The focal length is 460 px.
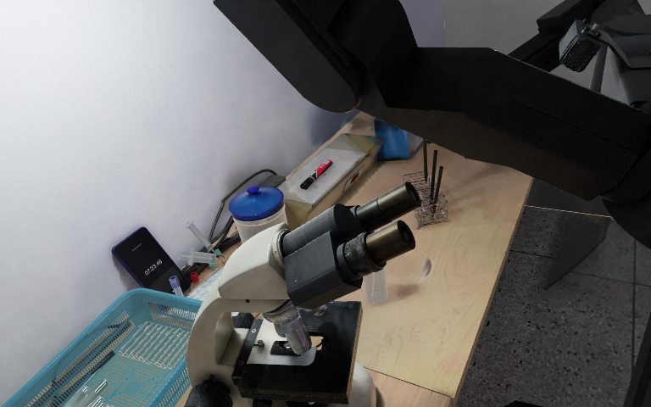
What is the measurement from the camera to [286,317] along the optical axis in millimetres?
483

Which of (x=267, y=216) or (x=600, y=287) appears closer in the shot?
(x=267, y=216)

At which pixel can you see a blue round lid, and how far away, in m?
(249, 209), 0.900 m

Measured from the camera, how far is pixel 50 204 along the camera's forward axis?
0.752 meters

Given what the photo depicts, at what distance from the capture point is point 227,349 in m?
0.576

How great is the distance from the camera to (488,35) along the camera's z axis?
2.292 m

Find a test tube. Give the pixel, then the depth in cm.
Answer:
(92,394), 72.7 cm

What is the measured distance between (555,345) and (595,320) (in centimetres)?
23.2

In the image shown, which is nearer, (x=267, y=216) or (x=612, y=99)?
(x=612, y=99)

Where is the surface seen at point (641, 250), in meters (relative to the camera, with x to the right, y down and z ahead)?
(1.524, 0.227, 2.226)

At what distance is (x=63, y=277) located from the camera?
2.592ft

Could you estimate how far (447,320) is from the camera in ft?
2.548

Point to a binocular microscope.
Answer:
(323, 249)

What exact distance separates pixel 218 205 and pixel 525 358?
4.627 feet

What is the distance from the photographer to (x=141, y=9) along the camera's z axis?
2.774 feet

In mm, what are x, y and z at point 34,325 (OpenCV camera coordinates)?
(-478, 200, 757)

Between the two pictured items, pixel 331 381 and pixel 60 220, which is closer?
pixel 331 381

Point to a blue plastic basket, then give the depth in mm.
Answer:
[26, 393], 701 mm

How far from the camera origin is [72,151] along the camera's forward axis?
772 millimetres

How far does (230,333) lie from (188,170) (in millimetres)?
504

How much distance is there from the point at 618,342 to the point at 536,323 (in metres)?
0.295
